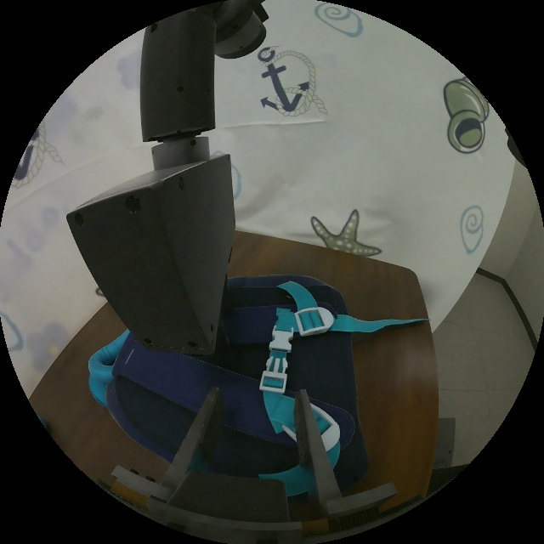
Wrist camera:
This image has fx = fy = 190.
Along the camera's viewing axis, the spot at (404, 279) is 34.1 centimeters out.
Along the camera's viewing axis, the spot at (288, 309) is 21.6 centimeters out.
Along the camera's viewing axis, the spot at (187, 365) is 15.1 centimeters out.
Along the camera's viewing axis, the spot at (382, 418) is 14.7 centimeters out.
